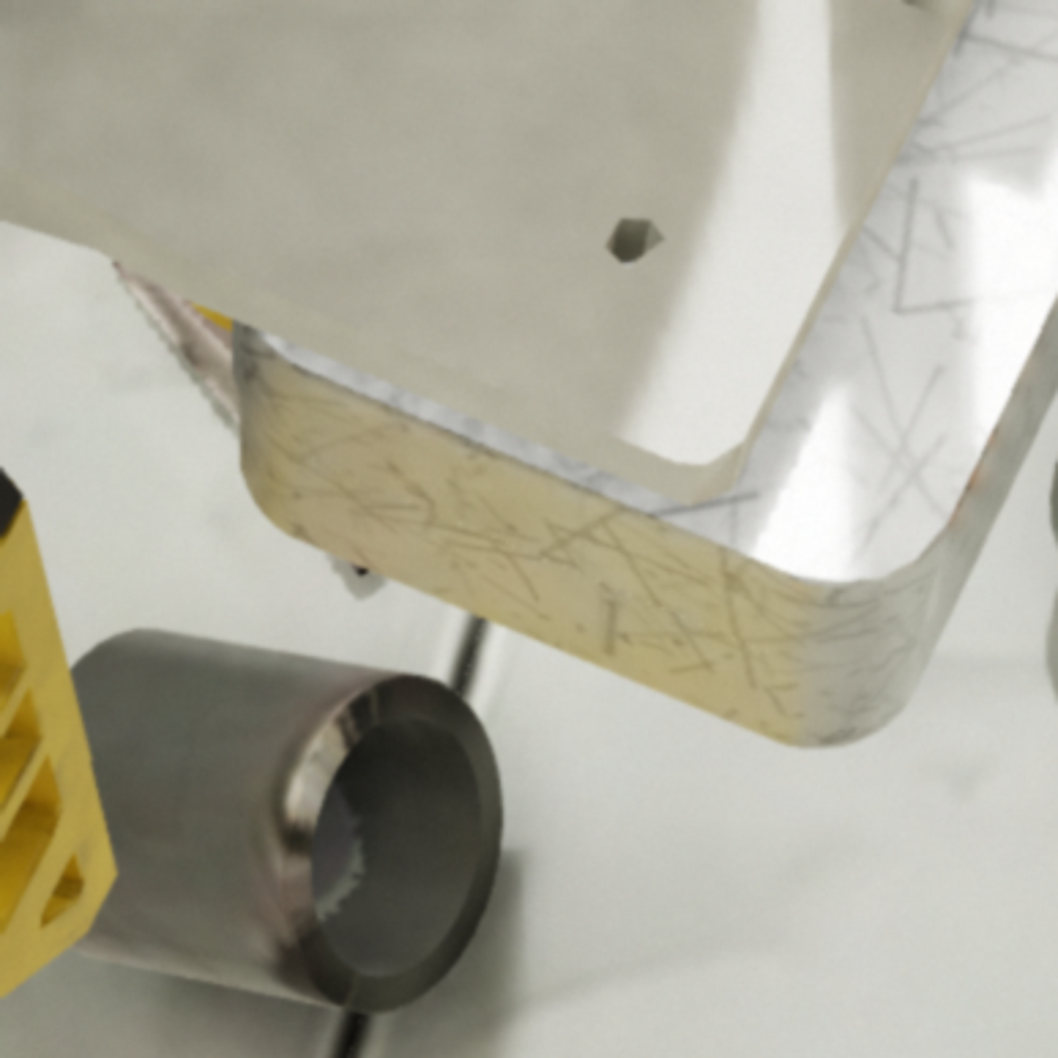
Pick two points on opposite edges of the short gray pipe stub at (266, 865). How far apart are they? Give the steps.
Actual size: about 2.4 cm
Edges: (244, 988), (304, 653)
Size in pixels = sqrt((304 - 244)^2 + (988 - 653)^2) = 340 px
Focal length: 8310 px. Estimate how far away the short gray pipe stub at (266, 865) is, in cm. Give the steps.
Distance = focal length * actual size / size in pixels = 8310 * 2.4 / 340 = 58.7 cm
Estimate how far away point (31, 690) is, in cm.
50.8
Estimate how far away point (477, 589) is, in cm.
46.2
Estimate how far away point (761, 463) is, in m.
0.45
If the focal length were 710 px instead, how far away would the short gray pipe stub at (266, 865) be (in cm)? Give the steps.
Distance = focal length * actual size / size in pixels = 710 * 2.4 / 340 = 5.0 cm
